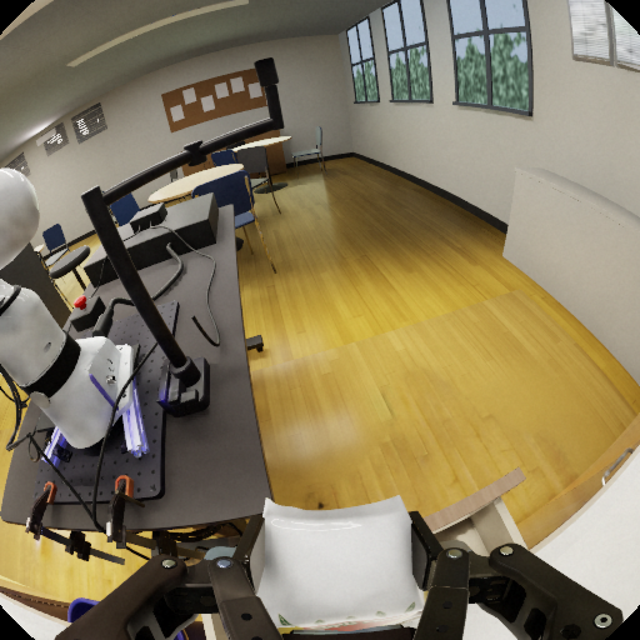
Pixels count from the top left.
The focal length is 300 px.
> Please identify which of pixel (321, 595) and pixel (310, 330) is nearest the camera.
pixel (321, 595)
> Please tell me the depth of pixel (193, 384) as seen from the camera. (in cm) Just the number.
42.4
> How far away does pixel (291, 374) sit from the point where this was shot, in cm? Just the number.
146.7
